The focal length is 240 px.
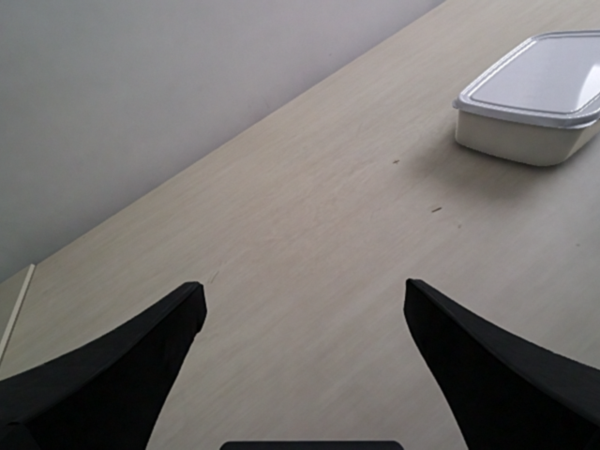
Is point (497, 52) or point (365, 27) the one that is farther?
point (365, 27)

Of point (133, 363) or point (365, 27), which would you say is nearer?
point (133, 363)

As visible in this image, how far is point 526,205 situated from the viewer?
0.26 meters

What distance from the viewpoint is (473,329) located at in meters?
0.08

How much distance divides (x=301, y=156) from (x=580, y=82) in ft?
1.15

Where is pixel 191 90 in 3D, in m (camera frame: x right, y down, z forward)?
(-0.227, -0.282, 0.503)

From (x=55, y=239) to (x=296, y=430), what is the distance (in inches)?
25.12

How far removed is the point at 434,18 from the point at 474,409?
34.73 inches

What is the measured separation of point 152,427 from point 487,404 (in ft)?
0.34

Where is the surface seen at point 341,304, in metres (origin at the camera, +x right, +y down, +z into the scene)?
(0.043, 0.083, 0.256)

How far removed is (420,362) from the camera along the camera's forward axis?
0.20 m

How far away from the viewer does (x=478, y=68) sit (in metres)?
0.43

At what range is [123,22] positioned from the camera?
0.40 m

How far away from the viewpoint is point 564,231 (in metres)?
0.23

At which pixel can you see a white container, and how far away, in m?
[513,134], 0.271 m

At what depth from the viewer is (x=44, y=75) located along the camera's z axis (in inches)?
15.40

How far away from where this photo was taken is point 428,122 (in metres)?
0.39

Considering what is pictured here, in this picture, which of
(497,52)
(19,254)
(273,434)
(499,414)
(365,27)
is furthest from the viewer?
(365,27)
